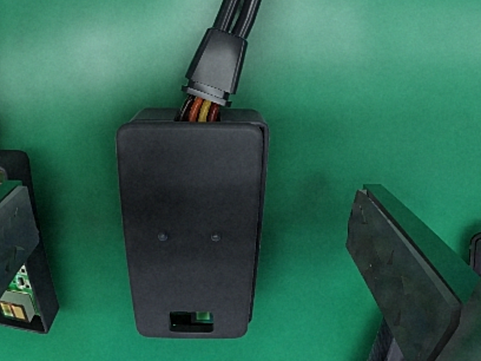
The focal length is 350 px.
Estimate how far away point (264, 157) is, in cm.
8.6
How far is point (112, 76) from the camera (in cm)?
9.2
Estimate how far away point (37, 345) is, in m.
0.14
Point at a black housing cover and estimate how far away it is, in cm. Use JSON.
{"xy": [171, 164], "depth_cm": 8.2}
